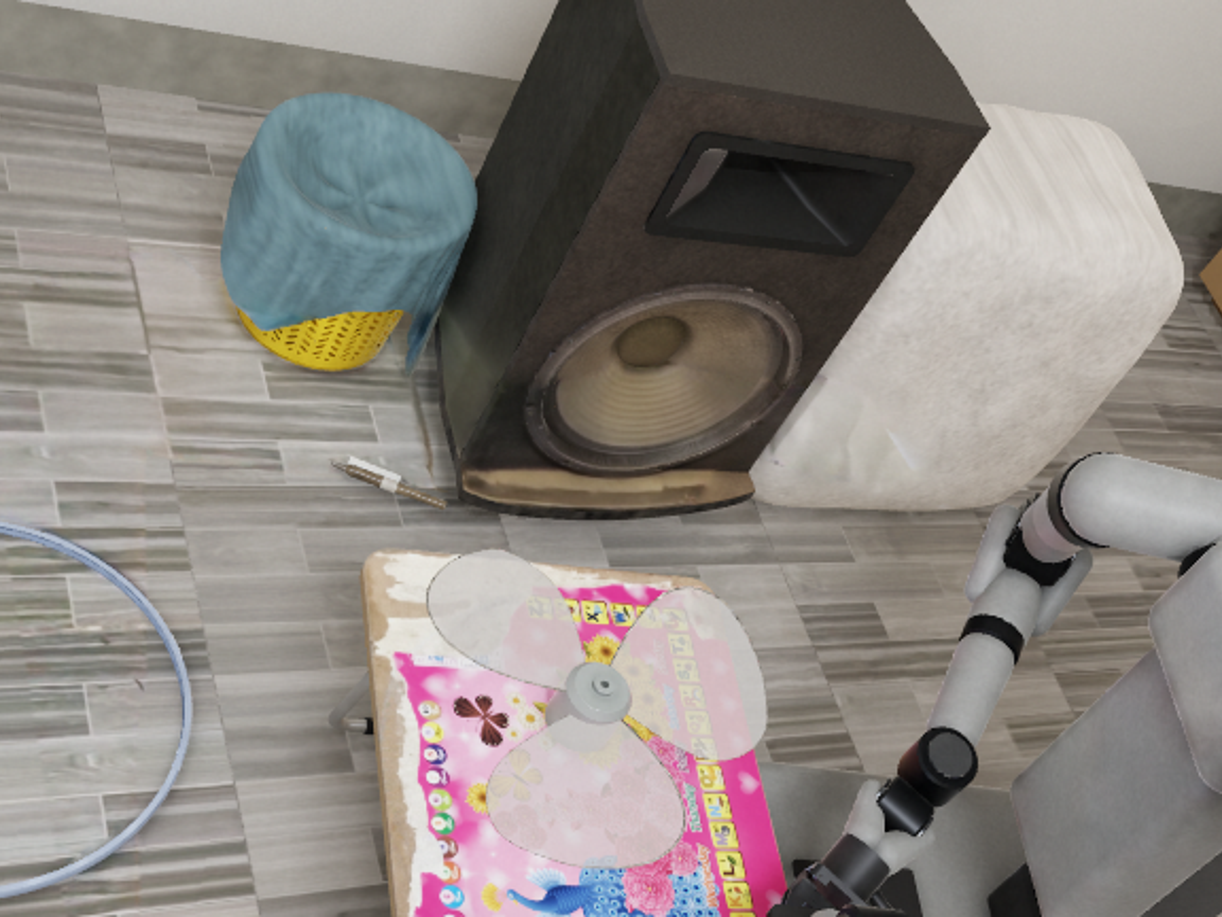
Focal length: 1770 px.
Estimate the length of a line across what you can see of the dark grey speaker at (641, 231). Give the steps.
Physical size ≈ 50.0 cm
Opposite edges: (485, 159), (850, 328)
Apparent size = √((850 − 485)² + (328 − 159)²) = 402 px
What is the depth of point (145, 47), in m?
2.42
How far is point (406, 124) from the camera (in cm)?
226.9
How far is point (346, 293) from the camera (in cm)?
214.0
